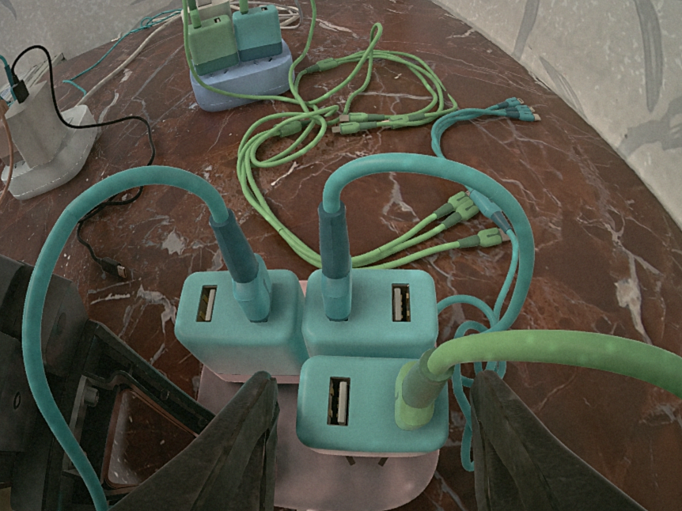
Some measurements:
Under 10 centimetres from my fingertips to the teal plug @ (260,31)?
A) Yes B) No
B
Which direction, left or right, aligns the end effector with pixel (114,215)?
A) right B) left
B
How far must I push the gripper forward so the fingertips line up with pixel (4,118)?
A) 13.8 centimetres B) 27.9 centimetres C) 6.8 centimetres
A
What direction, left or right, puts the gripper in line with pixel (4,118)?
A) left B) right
A
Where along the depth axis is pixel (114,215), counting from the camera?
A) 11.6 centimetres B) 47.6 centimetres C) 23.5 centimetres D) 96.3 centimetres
C
